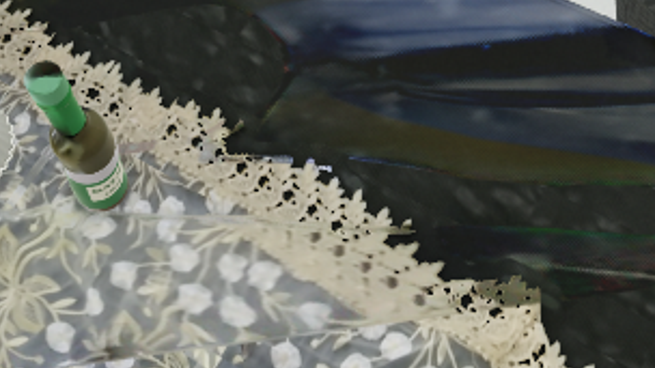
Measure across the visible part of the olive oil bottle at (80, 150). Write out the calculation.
Physical span ~ 5.1 cm
Endpoints: (60, 161), (112, 135)
Span in pixels = sqrt((112 - 60)**2 + (161 - 135)**2) = 58 px
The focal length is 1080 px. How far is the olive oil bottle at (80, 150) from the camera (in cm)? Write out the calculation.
Depth = focal length * physical span / span in pixels = 1080 * 5.1 / 58 = 95.0 cm
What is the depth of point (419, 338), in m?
0.930
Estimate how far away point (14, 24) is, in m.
1.167
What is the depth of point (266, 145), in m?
1.048
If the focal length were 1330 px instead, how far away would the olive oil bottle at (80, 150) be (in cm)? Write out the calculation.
Depth = focal length * physical span / span in pixels = 1330 * 5.1 / 58 = 116.9 cm
